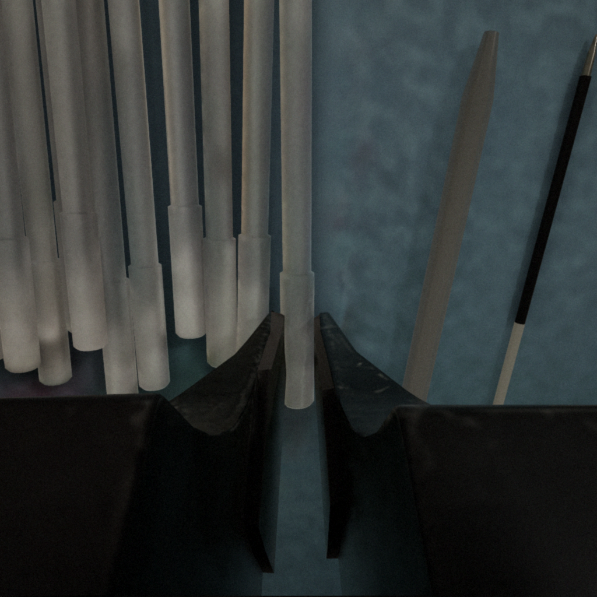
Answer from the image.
What's the as-the-crow-flies distance from the plastic barrel near (470, 115) to the finished pen near (297, 185)?
Options: 0.03 m | 0.16 m | 0.09 m | 0.05 m
Answer:
0.05 m
Quick check: how far is the spot at (252, 577) from the spot at (263, 84)?
Options: 0.12 m | 0.25 m
Answer:
0.12 m
The plastic barrel near (470, 115) — depth?
Options: 0.84 m | 0.14 m | 0.25 m | 0.46 m
Answer:
0.14 m
What depth does the camera see the spot at (63, 365) at?
Options: 0.11 m | 0.23 m | 0.16 m
Answer:
0.16 m
Quick check: how far is the spot at (134, 47) from the black refill near (582, 88)?
Options: 0.26 m | 0.18 m | 0.13 m
Answer:
0.13 m
What depth does the camera see the finished pen near (297, 185) at?
Options: 0.07 m | 0.13 m
Answer:
0.13 m
Camera-to-black refill near (582, 88) range?
Options: 0.65 m | 0.23 m | 0.39 m | 0.14 m
Answer:
0.14 m
